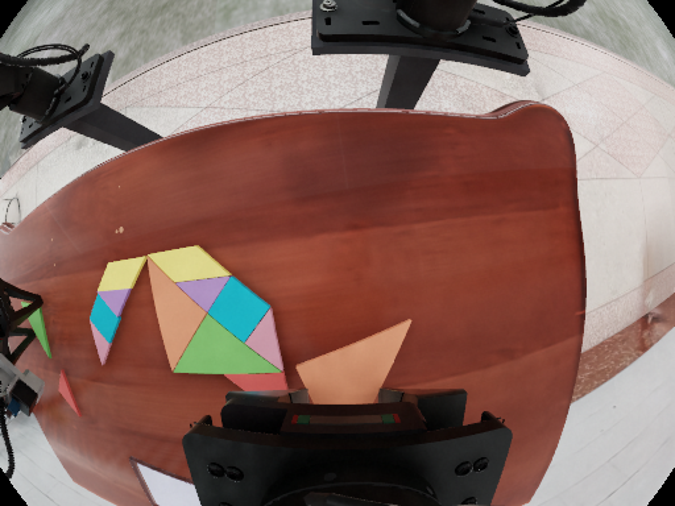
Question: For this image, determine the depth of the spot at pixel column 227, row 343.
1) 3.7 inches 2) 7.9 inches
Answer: 2

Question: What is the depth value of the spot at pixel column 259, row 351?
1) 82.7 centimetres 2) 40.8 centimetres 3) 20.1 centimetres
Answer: 3

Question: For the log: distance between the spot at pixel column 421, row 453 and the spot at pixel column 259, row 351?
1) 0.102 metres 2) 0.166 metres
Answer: 2

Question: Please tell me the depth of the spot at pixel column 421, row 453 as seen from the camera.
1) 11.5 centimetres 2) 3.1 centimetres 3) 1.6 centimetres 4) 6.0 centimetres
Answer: 4

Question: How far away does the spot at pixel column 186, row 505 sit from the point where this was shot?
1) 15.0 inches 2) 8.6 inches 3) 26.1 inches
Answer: 2

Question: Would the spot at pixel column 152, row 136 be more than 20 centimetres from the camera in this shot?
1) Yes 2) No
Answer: 1

